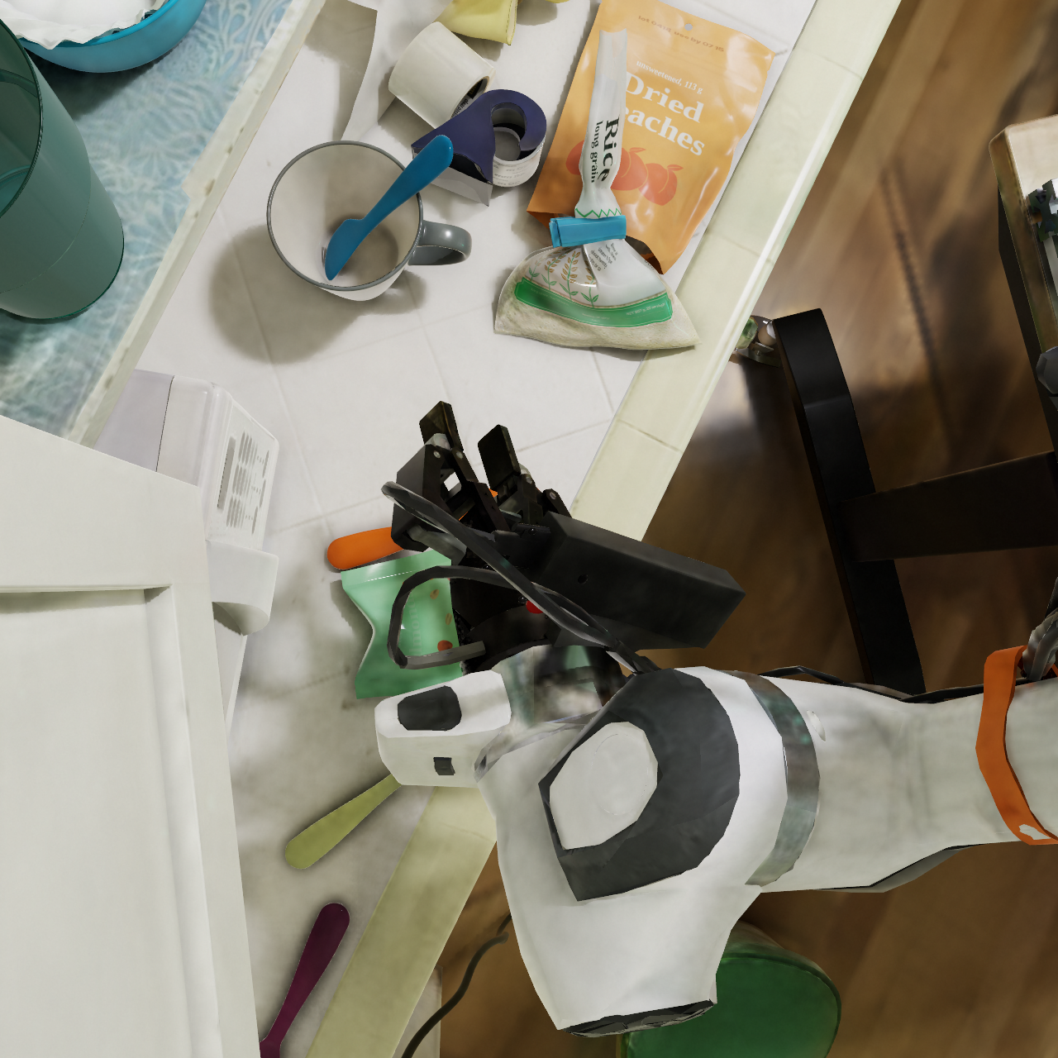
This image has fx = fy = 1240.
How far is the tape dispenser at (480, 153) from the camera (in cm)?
88.7
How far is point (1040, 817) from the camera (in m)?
0.493
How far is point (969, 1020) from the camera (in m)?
1.811
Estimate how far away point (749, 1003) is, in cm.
156.3
